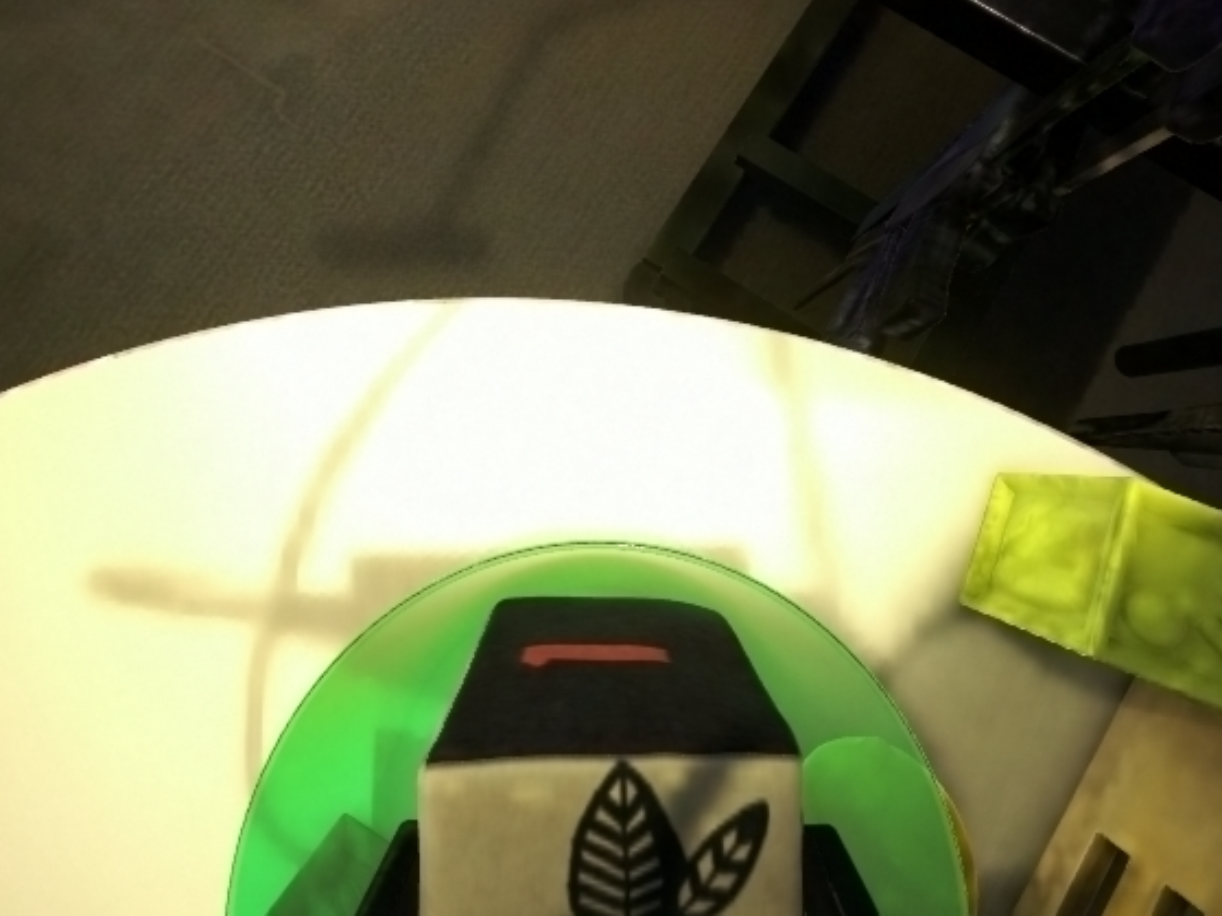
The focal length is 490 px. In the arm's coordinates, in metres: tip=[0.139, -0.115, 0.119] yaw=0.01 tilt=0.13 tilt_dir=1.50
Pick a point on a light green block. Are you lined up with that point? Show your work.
Light green block: pixel (1179, 586)
Spot straight below the gripper: (614, 717)
Error right in the image ~ 0.161 m
Error up in the image ~ 0.052 m
Image right, in the arm's axes = (cos(yaw), sin(yaw)) = (cos(0.01), sin(0.01)) = (1.000, 0.010)
Image up, in the arm's axes = (-sin(yaw), cos(yaw)) = (-0.010, 1.000)
Move = error right * image right + error up * image up = 0.161 * (1.000, 0.010) + 0.052 * (-0.010, 1.000) = (0.160, 0.054) m
New position = tip + move = (0.139, -0.115) + (0.160, 0.054) = (0.299, -0.061) m
Length of the move = sqrt(0.160**2 + 0.054**2) = 0.169 m
Lined up (within 0.02 m)? 0.169 >= 0.02, so no
